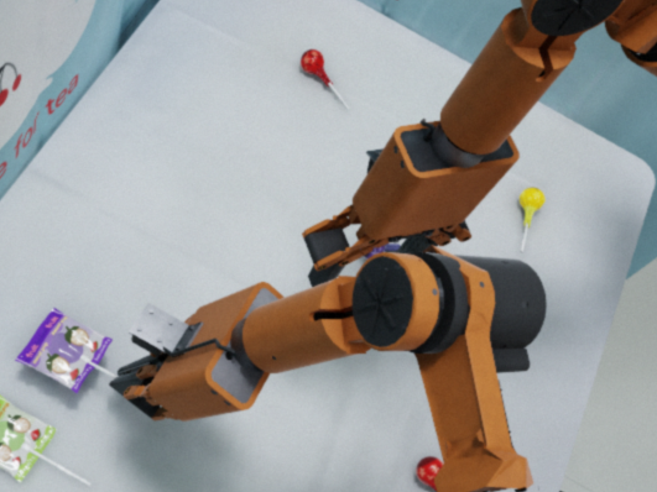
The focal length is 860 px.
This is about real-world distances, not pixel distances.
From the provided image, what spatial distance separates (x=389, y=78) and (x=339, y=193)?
0.178 m

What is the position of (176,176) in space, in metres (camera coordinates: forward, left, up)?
(0.864, 0.153, 0.070)

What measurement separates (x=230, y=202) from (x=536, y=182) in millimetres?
359

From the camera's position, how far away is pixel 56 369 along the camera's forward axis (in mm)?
691

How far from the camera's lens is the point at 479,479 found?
0.425 m

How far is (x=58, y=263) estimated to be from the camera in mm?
780

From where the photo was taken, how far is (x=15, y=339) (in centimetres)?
73.3

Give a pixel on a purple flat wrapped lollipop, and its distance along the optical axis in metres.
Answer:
(73, 340), 0.708 metres

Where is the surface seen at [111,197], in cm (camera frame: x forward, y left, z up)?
(83.0, 21.1, 4.8)

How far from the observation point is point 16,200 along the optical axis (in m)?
0.797

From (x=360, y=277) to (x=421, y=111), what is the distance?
0.576 meters

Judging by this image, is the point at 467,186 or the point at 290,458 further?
the point at 290,458

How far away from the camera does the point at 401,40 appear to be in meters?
1.050

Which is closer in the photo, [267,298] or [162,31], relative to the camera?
[267,298]

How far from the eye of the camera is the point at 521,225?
96.8 cm

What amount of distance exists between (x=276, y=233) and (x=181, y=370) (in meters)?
0.327

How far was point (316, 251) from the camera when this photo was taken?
64.1cm
